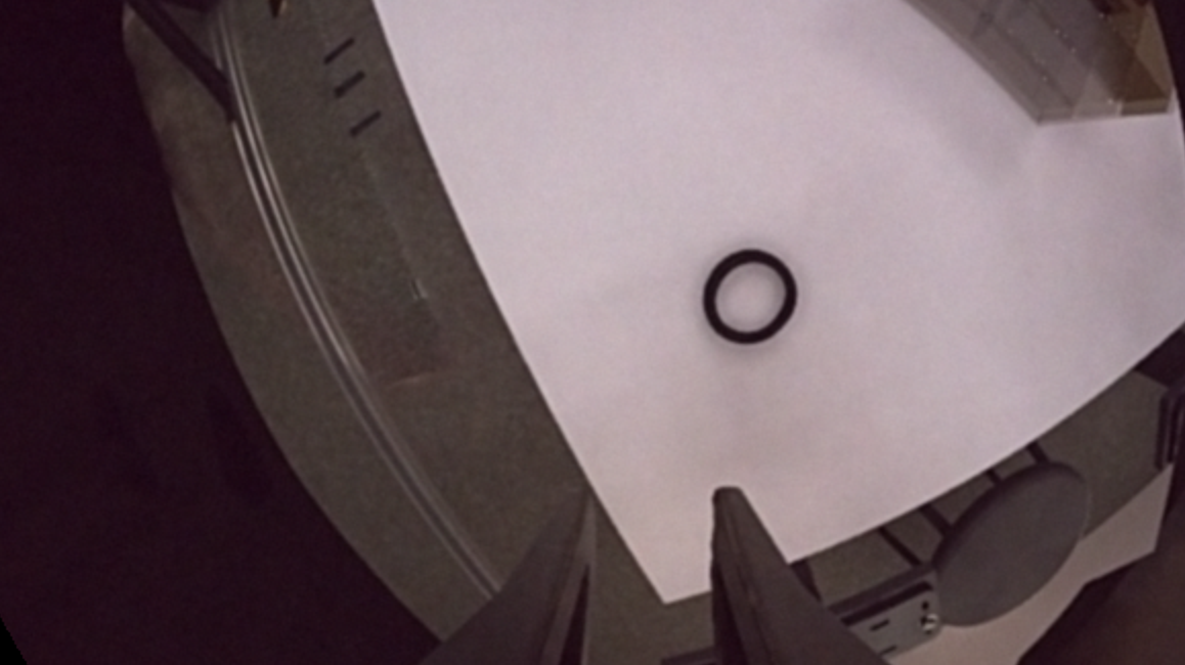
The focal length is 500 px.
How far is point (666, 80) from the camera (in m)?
0.226
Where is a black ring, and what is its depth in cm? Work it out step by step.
Position in the image: (791, 299)
Opposite edges: (714, 331), (783, 262)
Apparent size = √((783 − 714)² + (331 − 262)²) = 98 px
True size ≈ 4.7 cm
Distance from the camera = focal length × true size / apparent size = 500 × 4.7 / 98 = 24.0 cm
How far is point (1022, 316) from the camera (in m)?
0.245
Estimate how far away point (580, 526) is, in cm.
7.9
